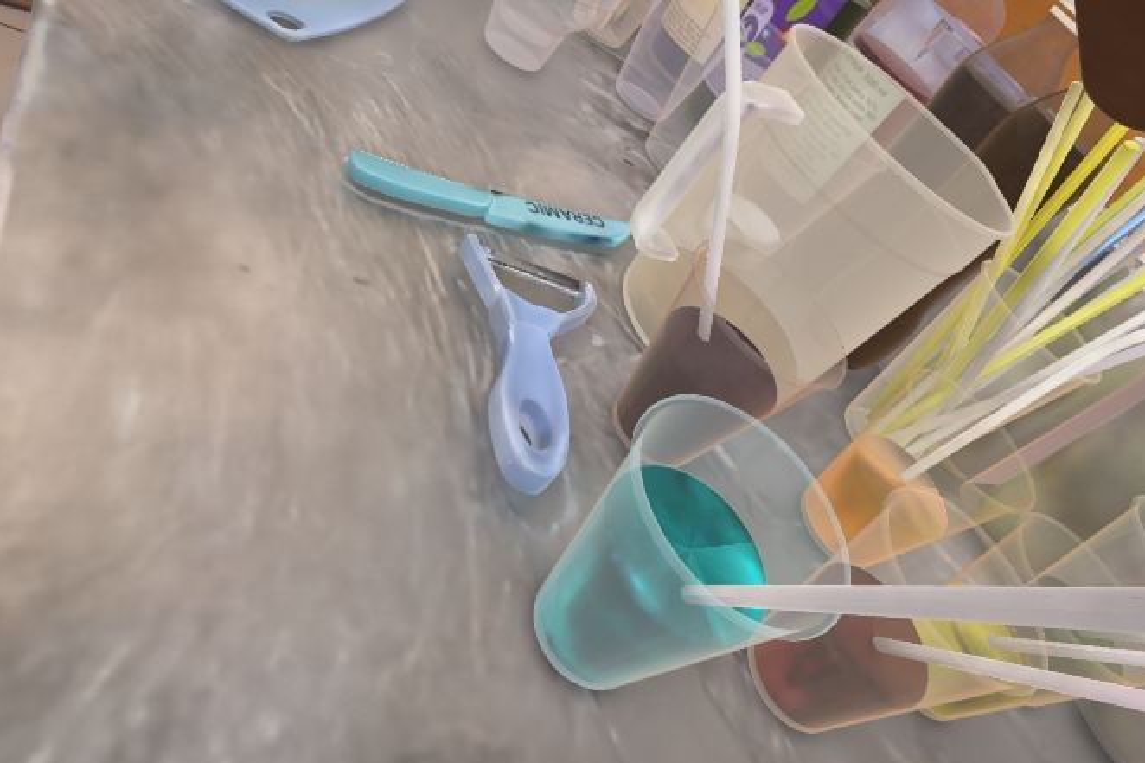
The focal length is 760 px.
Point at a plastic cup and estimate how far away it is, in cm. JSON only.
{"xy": [649, 526], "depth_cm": 18.4}
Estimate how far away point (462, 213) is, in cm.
36.2
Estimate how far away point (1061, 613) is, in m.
0.096
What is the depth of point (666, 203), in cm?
31.9
